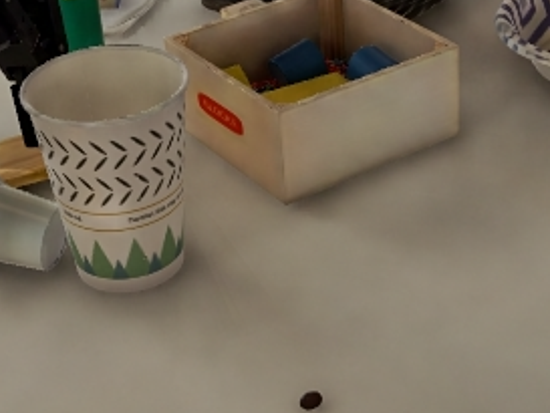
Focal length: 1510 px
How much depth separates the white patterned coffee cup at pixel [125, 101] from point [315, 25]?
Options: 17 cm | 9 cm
17 cm
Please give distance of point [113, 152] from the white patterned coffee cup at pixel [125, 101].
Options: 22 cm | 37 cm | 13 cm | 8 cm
8 cm
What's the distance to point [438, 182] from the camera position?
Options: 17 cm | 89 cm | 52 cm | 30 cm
89 cm
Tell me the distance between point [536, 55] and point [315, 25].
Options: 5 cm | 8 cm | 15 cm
15 cm
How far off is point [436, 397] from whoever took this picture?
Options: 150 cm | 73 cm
73 cm
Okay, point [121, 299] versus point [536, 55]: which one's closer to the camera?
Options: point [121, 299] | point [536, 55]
point [121, 299]
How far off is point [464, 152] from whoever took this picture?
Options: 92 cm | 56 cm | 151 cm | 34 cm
92 cm
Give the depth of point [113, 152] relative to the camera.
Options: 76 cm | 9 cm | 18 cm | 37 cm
76 cm
